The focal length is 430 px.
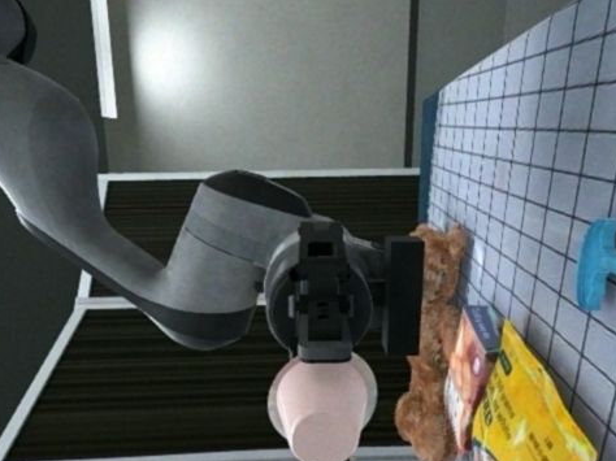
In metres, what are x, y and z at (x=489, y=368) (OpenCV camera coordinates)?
(0.216, 0.164, 0.498)

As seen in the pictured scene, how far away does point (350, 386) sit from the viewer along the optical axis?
175mm

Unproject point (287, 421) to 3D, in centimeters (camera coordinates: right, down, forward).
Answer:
(-0.8, 7.5, 16.6)

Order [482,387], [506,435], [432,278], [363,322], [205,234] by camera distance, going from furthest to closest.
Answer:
1. [432,278]
2. [482,387]
3. [506,435]
4. [205,234]
5. [363,322]

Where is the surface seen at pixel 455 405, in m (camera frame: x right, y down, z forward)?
(0.206, 0.245, 0.585)

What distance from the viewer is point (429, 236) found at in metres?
0.674

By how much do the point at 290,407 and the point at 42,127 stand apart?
1.225 feet

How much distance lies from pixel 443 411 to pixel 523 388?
28.4cm

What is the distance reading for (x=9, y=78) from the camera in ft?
1.356

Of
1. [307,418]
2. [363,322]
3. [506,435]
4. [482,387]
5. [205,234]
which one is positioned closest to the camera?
[307,418]

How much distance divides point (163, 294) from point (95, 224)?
4.40 inches

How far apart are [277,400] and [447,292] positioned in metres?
0.543

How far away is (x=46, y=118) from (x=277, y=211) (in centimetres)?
22.9

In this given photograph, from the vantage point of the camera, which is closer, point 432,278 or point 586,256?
point 586,256

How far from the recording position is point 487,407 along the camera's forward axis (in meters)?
0.469

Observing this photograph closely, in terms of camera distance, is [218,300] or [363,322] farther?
[218,300]

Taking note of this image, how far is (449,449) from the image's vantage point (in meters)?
0.631

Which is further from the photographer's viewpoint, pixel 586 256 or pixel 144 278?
pixel 144 278

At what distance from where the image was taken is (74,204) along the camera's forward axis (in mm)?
436

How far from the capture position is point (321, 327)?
6.94 inches

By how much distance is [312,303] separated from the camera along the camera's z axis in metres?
0.201

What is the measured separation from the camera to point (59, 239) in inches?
16.91

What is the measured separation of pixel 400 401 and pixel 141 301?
573 mm
